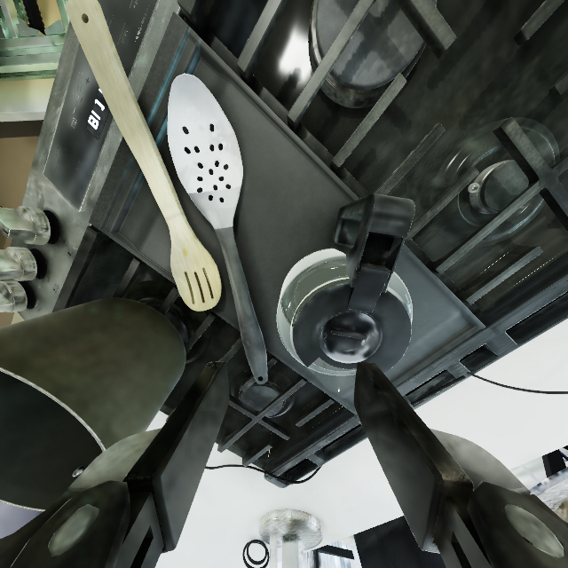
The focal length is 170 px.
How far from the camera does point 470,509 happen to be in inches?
1.15

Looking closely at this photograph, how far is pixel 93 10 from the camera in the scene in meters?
0.143

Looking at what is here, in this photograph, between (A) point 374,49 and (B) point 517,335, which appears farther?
(B) point 517,335

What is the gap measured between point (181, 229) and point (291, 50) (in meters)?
0.236

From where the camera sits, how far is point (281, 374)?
1.088 feet

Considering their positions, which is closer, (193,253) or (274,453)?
(193,253)

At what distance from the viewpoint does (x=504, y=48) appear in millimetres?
179

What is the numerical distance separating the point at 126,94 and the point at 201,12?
0.325 feet

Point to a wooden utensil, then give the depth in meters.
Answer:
(125, 104), 0.163 meters

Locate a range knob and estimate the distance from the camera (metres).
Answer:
[35, 226], 0.225 metres

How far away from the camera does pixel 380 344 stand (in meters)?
0.133

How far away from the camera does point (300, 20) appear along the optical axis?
0.596ft

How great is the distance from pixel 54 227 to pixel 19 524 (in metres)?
0.677

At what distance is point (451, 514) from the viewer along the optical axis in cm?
3.2

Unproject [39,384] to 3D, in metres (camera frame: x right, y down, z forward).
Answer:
(-0.169, 0.070, 0.117)

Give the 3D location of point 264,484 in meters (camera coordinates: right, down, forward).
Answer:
(-0.047, 0.493, 0.418)

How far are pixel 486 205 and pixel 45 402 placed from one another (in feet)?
2.001

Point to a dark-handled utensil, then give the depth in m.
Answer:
(185,89), 0.155 m

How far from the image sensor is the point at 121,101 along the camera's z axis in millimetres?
163

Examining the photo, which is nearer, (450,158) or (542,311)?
(450,158)
